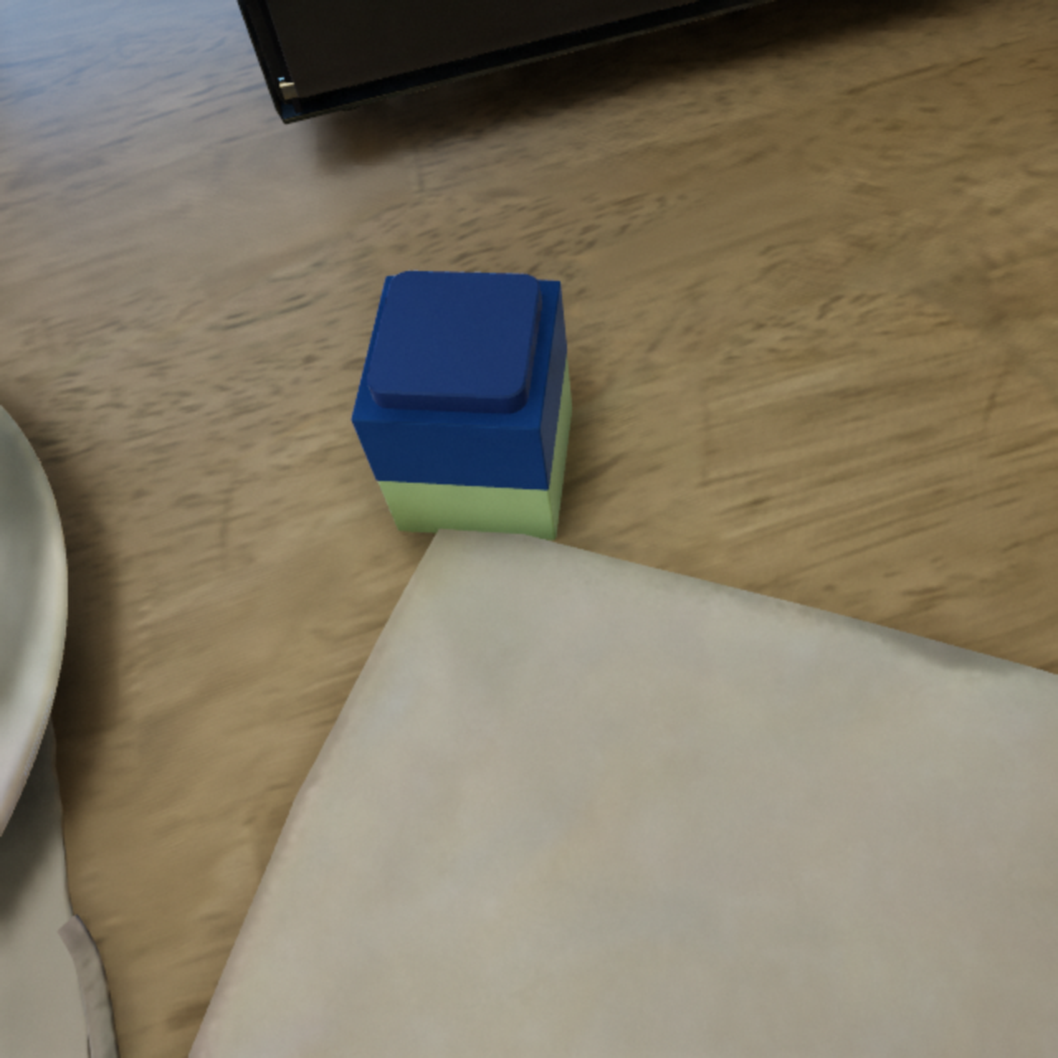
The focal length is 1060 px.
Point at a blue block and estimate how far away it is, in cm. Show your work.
Pixel: (450, 414)
Edge pixels: (453, 485), (465, 273)
Size in pixels = sqrt((465 - 453)^2 + (485 - 273)^2) = 212 px
True size ≈ 3.7 cm
Distance = focal length * true size / size in pixels = 1060 * 3.7 / 212 = 18.5 cm
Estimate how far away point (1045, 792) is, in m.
0.17
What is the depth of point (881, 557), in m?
0.20
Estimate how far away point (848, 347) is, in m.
0.22
